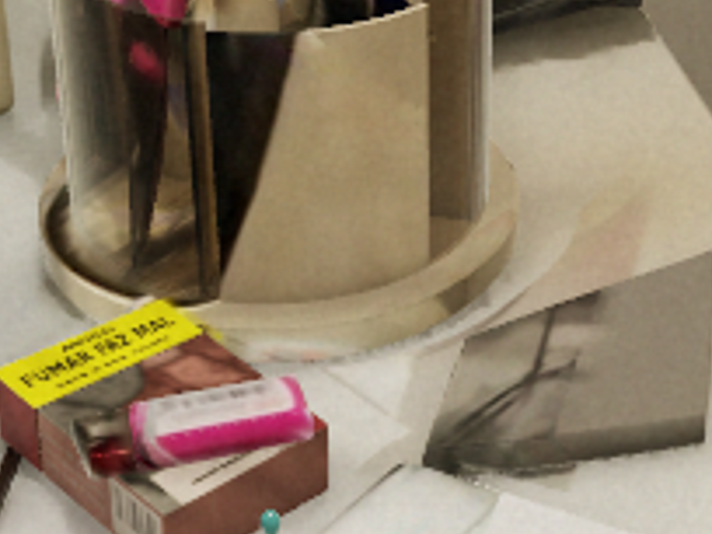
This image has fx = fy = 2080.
Q: Please report how much more distance separates the camera from the point at (654, 85) than from the pink lighter near (106, 438). (Unit: mm) Answer in a sentence.
A: The point at (654, 85) is more remote from the camera than the pink lighter near (106, 438) by 240 mm.
Q: what depth is the point at (368, 106) at
(Unit: mm) Answer in a sentence.
A: The distance between the lens and the point at (368, 106) is 660 mm.
Q: Estimate the camera's range to the point at (420, 500). (Unit: mm) Answer in a sentence.
A: Relative to the camera, the point at (420, 500) sits at a depth of 600 mm.
Q: How far into the scene is the point at (382, 504), counting from the camera? (Unit: mm) Answer in a sentence.
A: Along the camera's viewing axis, the point at (382, 504) is 600 mm out.
Q: distance from the point at (357, 33) to the pink lighter near (106, 438)? (Unit: mm) Answer in a sentence.
A: Going straight from the point at (357, 33) to the pink lighter near (106, 438) covers 144 mm.
Q: Depth estimate for the point at (357, 33), please. (Unit: mm) Answer in a sentence.
A: Looking through the camera, the point at (357, 33) is about 645 mm away.
